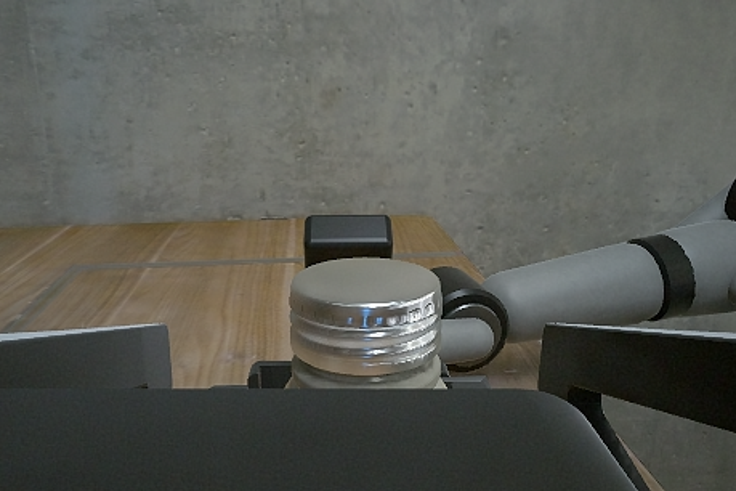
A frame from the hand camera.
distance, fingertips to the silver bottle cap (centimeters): 2.3
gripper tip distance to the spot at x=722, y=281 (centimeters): 43.9
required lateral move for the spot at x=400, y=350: right
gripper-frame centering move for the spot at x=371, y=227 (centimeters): right by 1.5, down by 2.2
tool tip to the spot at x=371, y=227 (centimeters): 18.5
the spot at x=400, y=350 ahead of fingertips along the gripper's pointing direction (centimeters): 2.3
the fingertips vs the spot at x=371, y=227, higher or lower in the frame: lower
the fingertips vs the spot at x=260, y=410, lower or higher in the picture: higher
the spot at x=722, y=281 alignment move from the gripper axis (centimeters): right by 27.6, down by 9.9
